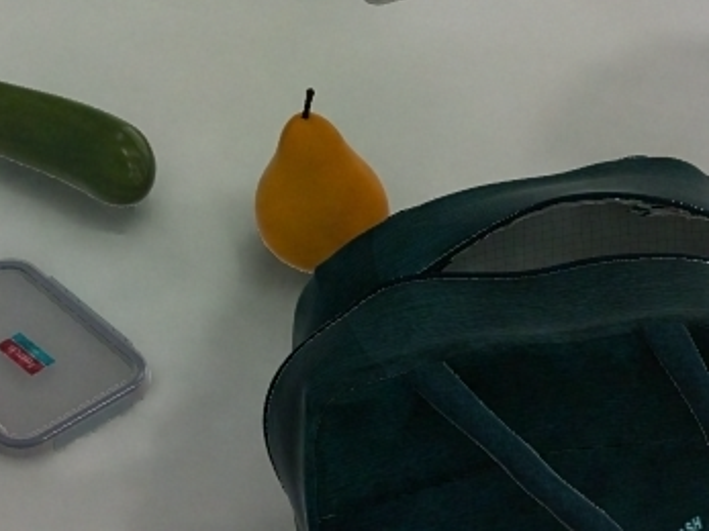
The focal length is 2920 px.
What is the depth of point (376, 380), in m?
1.163
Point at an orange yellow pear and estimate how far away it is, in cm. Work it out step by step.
Location: (293, 192)
Edges: (255, 222), (353, 149)
Span in the image = sqrt((353 - 255)^2 + (222 - 149)^2) = 122 px
Physical span ≈ 6.2 cm
Distance = focal length * physical span / span in the image = 2920 * 6.2 / 122 = 148.4 cm
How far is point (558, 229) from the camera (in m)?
1.256
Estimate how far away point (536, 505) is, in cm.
119.3
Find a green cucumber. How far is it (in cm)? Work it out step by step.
Location: (97, 152)
Edges: (8, 158), (38, 90)
Span in the image = sqrt((38 - 8)^2 + (158 - 90)^2) = 74 px
Physical span ≈ 4.0 cm
Distance = focal length * physical span / span in the image = 2920 * 4.0 / 74 = 157.8 cm
